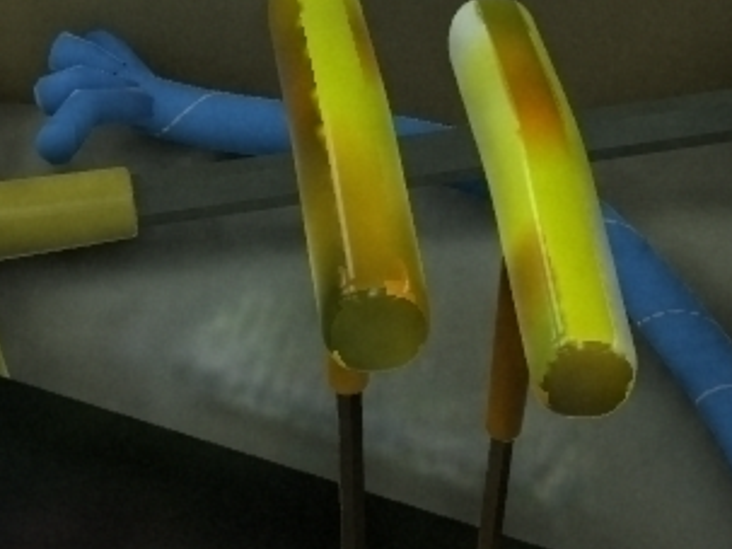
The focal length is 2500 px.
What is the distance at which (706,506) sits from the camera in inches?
16.76

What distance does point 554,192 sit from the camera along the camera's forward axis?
0.30 meters

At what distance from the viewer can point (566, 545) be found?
0.42 m

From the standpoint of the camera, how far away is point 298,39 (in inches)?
12.37

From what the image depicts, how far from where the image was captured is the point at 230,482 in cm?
38.5

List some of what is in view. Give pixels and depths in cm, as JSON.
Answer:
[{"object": "short yellow handled hex key", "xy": [346, 107], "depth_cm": 29.8}, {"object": "shortest yellow handled hex key", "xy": [583, 363], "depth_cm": 27.9}]

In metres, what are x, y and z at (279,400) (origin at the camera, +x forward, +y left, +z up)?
(0.447, 0.016, -0.022)

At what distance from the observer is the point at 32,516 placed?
36.9 centimetres

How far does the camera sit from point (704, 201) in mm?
506

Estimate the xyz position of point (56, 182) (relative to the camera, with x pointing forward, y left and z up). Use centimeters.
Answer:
(47.0, 5.8, 1.7)

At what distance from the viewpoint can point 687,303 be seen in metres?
0.45

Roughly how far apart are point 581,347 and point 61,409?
133 mm
